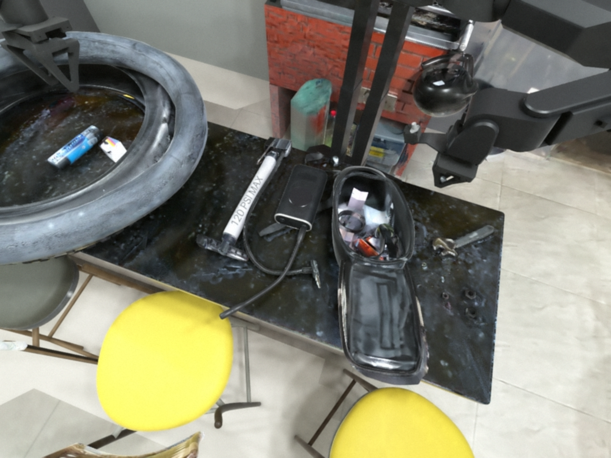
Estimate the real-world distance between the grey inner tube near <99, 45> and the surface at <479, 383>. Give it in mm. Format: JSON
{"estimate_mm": 992}

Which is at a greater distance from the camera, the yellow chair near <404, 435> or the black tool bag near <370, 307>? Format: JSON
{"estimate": "yellow chair"}

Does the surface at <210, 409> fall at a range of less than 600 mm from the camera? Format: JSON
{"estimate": false}

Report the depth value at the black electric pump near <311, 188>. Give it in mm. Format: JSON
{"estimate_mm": 660}

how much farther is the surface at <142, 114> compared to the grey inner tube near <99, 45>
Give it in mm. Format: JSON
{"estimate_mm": 123}

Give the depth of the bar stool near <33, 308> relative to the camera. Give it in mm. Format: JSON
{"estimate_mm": 854}

